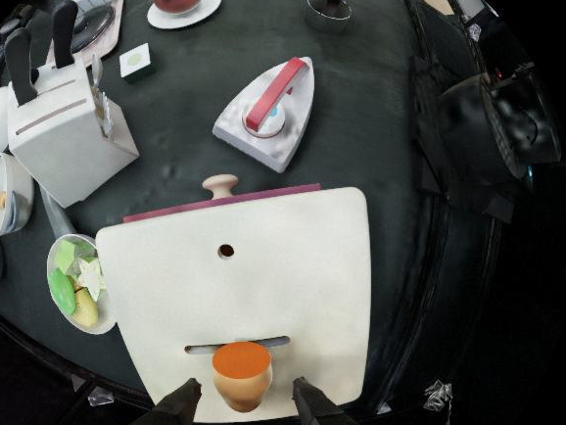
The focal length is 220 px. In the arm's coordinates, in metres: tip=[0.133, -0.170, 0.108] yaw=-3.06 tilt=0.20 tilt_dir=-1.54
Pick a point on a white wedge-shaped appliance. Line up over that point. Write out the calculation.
White wedge-shaped appliance: pixel (284, 97)
Spot straight below the gripper: (247, 363)
Gap right in the picture ~ 0.033 m
Gap up in the picture ~ 0.189 m
Picture right, in the arm's axes = (cos(yaw), sin(yaw)) = (cos(-3.06), sin(-3.06)) = (-0.997, -0.082)
Picture up, in the arm's axes = (-sin(yaw), cos(yaw)) = (0.082, -0.997)
Move = gap right * picture right + gap up * picture up = 0.033 * (-0.997, -0.082) + 0.189 * (0.082, -0.997) = (-0.017, -0.191) m
Goal = tip + move = (0.133, -0.170) + (-0.017, -0.191) = (0.116, -0.361) m
Length of the move = sqrt((-0.017)**2 + (-0.191)**2) = 0.192 m
Lined up already (within 0.02 m)? 0.192 >= 0.02, so no
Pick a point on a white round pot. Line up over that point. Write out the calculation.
White round pot: pixel (17, 203)
Spot straight below the gripper: (247, 363)
Gap right in the picture ~ -0.286 m
Gap up in the picture ~ 0.103 m
Picture right, in the arm's axes = (cos(yaw), sin(yaw)) = (cos(-3.06), sin(-3.06)) = (-0.997, -0.082)
Picture up, in the arm's axes = (-sin(yaw), cos(yaw)) = (0.082, -0.997)
Move = gap right * picture right + gap up * picture up = -0.286 * (-0.997, -0.082) + 0.103 * (0.082, -0.997) = (0.294, -0.079) m
Goal = tip + move = (0.133, -0.170) + (0.294, -0.079) = (0.427, -0.249) m
Length of the move = sqrt(0.294**2 + (-0.079)**2) = 0.304 m
Lined up already (within 0.02 m)? 0.304 >= 0.02, so no
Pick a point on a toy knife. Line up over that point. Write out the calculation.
Toy knife: pixel (63, 61)
Spot straight below the gripper: (247, 363)
Gap right in the picture ~ -0.130 m
Gap up in the picture ~ 0.196 m
Picture right, in the arm's axes = (cos(yaw), sin(yaw)) = (cos(-3.06), sin(-3.06)) = (-0.997, -0.082)
Picture up, in the arm's axes = (-sin(yaw), cos(yaw)) = (0.082, -0.997)
Move = gap right * picture right + gap up * picture up = -0.130 * (-0.997, -0.082) + 0.196 * (0.082, -0.997) = (0.146, -0.185) m
Goal = tip + move = (0.133, -0.170) + (0.146, -0.185) = (0.279, -0.355) m
Length of the move = sqrt(0.146**2 + (-0.185)**2) = 0.236 m
Lined up already (within 0.02 m)? 0.236 >= 0.02, so no
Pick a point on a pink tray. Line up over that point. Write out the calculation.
Pink tray: pixel (109, 41)
Spot straight below the gripper: (247, 363)
Gap right in the picture ~ -0.196 m
Gap up in the picture ~ 0.328 m
Picture right, in the arm's axes = (cos(yaw), sin(yaw)) = (cos(-3.06), sin(-3.06)) = (-0.997, -0.082)
Picture up, in the arm's axes = (-sin(yaw), cos(yaw)) = (0.082, -0.997)
Move = gap right * picture right + gap up * picture up = -0.196 * (-0.997, -0.082) + 0.328 * (0.082, -0.997) = (0.222, -0.311) m
Goal = tip + move = (0.133, -0.170) + (0.222, -0.311) = (0.355, -0.481) m
Length of the move = sqrt(0.222**2 + (-0.311)**2) = 0.382 m
Lined up already (within 0.02 m)? 0.382 >= 0.02, so no
